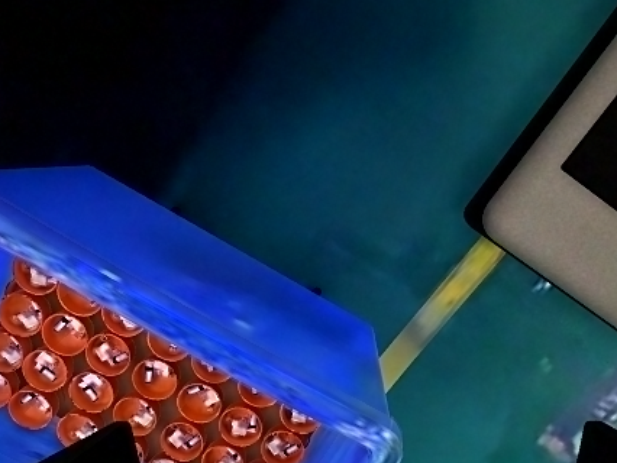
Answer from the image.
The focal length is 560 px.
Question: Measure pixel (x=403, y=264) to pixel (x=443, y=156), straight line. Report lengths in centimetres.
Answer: 20.7 cm

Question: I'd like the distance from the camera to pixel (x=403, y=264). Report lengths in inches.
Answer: 40.6 in

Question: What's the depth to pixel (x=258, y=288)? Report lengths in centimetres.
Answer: 69.0 cm

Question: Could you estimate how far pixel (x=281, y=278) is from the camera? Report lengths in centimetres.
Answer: 77.8 cm

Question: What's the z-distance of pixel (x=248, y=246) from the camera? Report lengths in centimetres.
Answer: 105.6 cm

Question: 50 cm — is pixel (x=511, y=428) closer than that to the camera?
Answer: no

